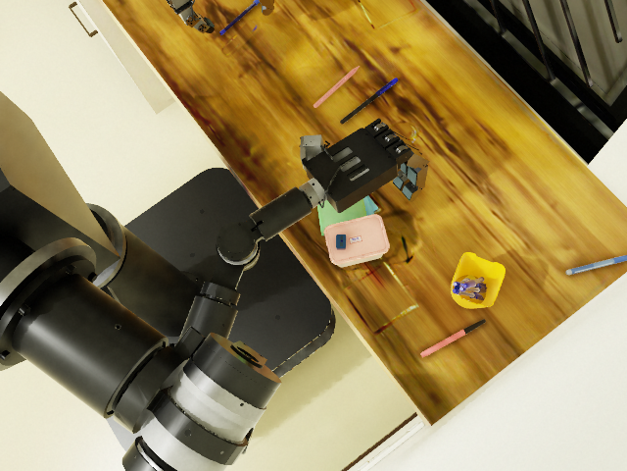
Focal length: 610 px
**Could you figure out which of the surface at 511,329 and the surface at 135,436 is farther away?**
The surface at 135,436.

**Could you figure out which of the surface at 361,80 and the surface at 414,372 is farther away?**
The surface at 361,80.

**Could you figure out which of the surface at 180,329 and the surface at 511,134 is farther away?**
The surface at 180,329.

